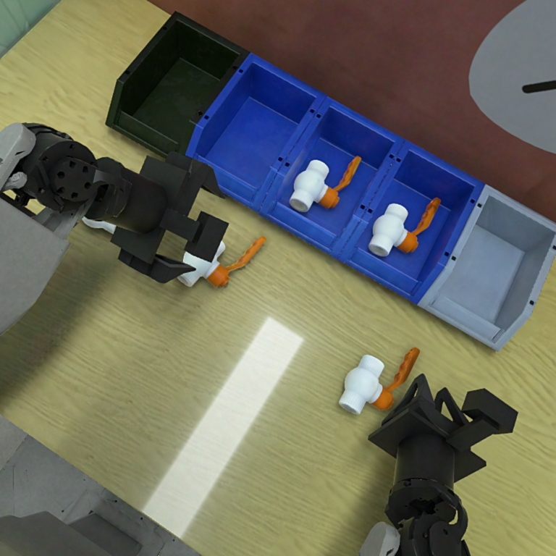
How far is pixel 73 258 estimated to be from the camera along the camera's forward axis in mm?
730

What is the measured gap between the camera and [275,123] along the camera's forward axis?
82.7cm

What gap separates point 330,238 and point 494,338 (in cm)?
25.1

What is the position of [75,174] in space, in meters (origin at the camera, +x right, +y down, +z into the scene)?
(-0.168, -0.086, 0.465)

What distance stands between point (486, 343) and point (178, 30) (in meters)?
0.60

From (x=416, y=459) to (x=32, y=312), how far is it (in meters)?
0.49

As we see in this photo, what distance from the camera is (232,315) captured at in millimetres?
732

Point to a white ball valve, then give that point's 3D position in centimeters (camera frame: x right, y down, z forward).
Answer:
(376, 394), at (12.2, 14.5, 69.1)

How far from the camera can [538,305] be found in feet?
2.59

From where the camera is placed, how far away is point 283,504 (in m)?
0.67

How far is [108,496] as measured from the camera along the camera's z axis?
108.7 centimetres

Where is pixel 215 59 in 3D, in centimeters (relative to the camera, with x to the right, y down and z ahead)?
(-9.0, -31.4, 80.4)

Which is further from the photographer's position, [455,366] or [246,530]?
[455,366]

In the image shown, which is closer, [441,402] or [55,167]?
[55,167]

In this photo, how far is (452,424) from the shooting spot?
0.58 meters

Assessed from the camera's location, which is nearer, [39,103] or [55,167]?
[55,167]

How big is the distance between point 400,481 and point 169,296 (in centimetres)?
36.7

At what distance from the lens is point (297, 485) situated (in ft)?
2.22
